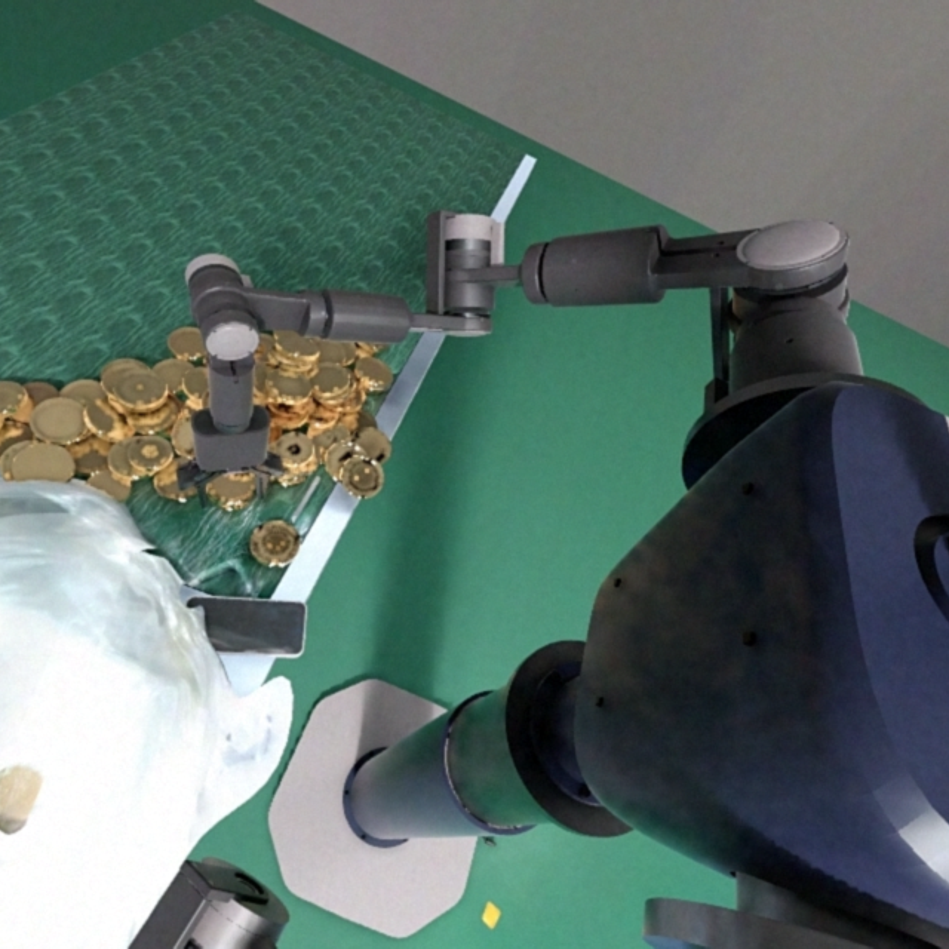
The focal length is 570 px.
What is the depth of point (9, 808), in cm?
55.0
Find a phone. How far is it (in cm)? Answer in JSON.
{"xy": [240, 617], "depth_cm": 77.2}
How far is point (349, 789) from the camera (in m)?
1.35
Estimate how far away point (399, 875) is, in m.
1.30
